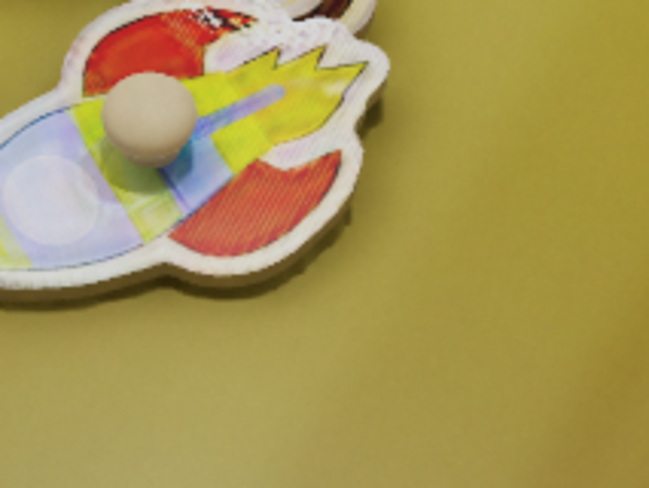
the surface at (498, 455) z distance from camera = 24.3 centimetres.
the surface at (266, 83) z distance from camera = 26.5 centimetres.
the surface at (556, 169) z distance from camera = 26.9 centimetres.
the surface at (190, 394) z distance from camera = 24.5 centimetres.
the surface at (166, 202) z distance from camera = 25.5 centimetres.
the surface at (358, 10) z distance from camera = 27.7 centimetres.
